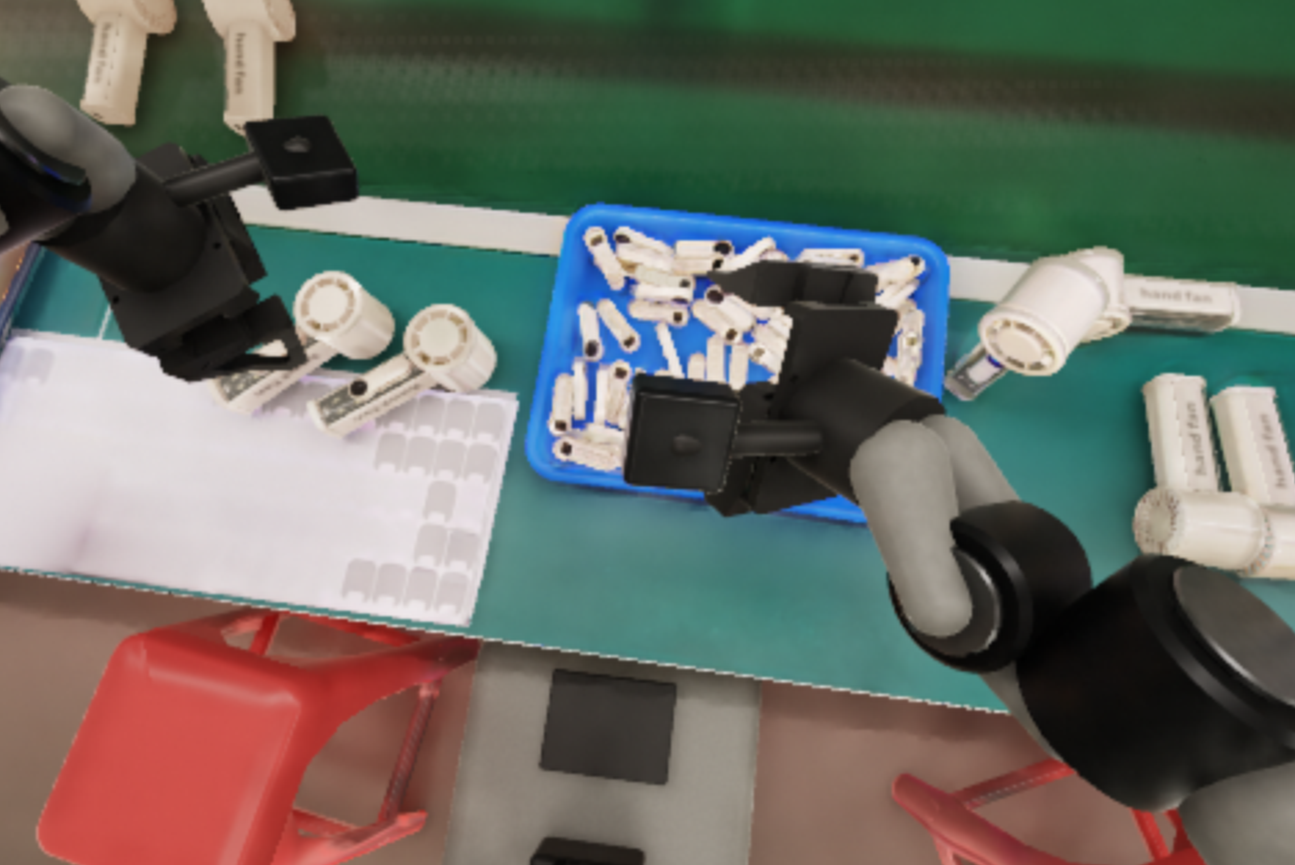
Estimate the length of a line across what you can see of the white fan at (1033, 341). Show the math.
Real size ≈ 5.8 cm
Endpoints: (996, 306), (1061, 367)
Size in pixels = √((1061 − 996)² + (367 − 306)²) = 89 px
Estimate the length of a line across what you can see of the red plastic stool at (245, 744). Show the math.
Real size ≈ 45.7 cm
Endpoints: (94, 696), (405, 795)
Size in pixels = √((405 − 94)² + (795 − 696)²) = 326 px
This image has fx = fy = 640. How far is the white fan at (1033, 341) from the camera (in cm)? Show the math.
Depth = focal length × real size ÷ size in pixels = 640 × 5.8 ÷ 89 = 41.7 cm
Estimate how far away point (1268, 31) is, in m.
0.629
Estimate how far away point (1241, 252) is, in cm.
57.9
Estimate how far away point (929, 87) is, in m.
0.628
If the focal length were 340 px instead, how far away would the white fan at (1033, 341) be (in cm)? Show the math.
Depth = focal length × real size ÷ size in pixels = 340 × 5.8 ÷ 89 = 22.2 cm
